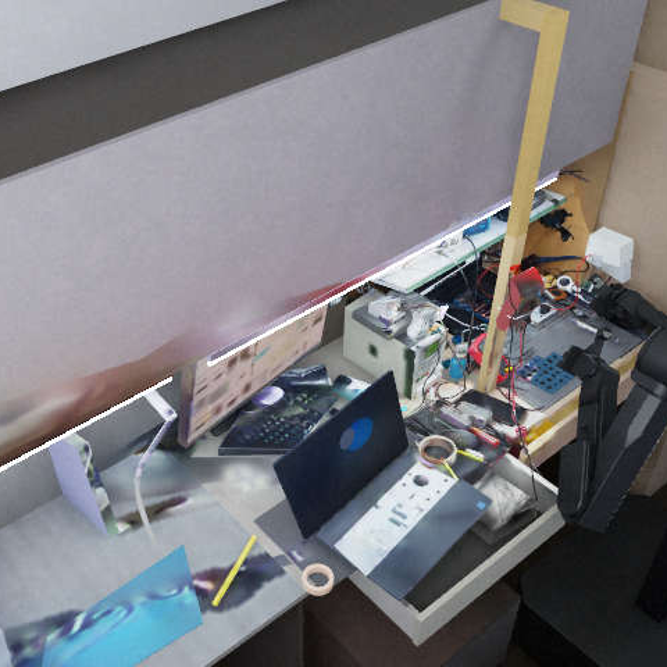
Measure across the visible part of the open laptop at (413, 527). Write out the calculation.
True span ≈ 25.1 cm
Edge pixels: (369, 486), (443, 555)
Span in the image = sqrt((443 - 369)^2 + (555 - 486)^2) = 101 px
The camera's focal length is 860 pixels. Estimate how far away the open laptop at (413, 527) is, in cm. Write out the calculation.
Distance from the camera = focal length * true span / span in the image = 860 * 25.1 / 101 = 213.7 cm
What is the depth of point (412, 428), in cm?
230.4
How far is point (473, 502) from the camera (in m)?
2.079
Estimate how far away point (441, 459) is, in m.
2.178
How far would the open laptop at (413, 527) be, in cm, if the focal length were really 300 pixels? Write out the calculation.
Distance from the camera = focal length * true span / span in the image = 300 * 25.1 / 101 = 74.6 cm
